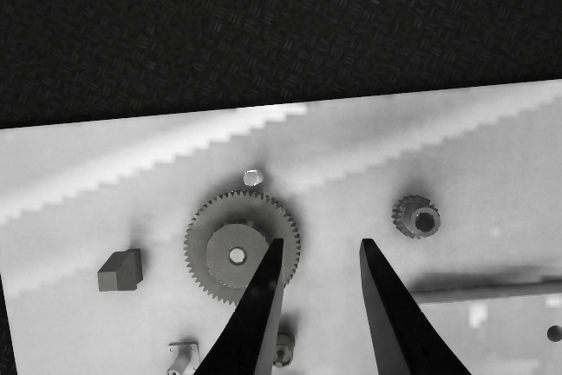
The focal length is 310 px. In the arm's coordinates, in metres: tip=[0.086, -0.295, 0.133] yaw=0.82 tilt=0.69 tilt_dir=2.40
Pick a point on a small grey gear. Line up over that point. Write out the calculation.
Small grey gear: pixel (405, 207)
Spot straight below the gripper: (318, 221)
Error right in the picture ≈ 0.045 m
Error up in the picture ≈ 0.009 m
Picture right, in the arm's axes = (cos(yaw), sin(yaw)) = (cos(0.82), sin(0.82)) = (0.682, 0.731)
Picture up, in the arm's axes = (-sin(yaw), cos(yaw)) = (-0.731, 0.682)
Move = error right × picture right + error up × picture up = 0.045 × (0.682, 0.731) + 0.009 × (-0.731, 0.682) = (0.024, 0.039) m
Target = tip + move = (0.086, -0.295) + (0.024, 0.039) = (0.110, -0.256) m
Length of the move = √(0.024² + 0.039²) = 0.046 m
Lined up before moving (within 0.02 m)? 0.046 ≥ 0.02, so no
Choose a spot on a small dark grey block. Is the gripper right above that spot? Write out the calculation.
Small dark grey block: pixel (118, 273)
Spot straight below the gripper: (318, 221)
Error right in the picture ≈ -0.100 m
Error up in the picture ≈ -0.021 m
Picture right, in the arm's axes = (cos(yaw), sin(yaw)) = (cos(0.82), sin(0.82)) = (0.682, 0.731)
Picture up, in the arm's axes = (-sin(yaw), cos(yaw)) = (-0.731, 0.682)
Move = error right × picture right + error up × picture up = -0.100 × (0.682, 0.731) + (-0.021) × (-0.731, 0.682) = (-0.053, -0.087) m
Target = tip + move = (0.086, -0.295) + (-0.053, -0.087) = (0.033, -0.382) m
Length of the move = √((-0.053)² + (-0.087)²) = 0.102 m
Lined up (within 0.02 m)? 0.102 ≥ 0.02, so no
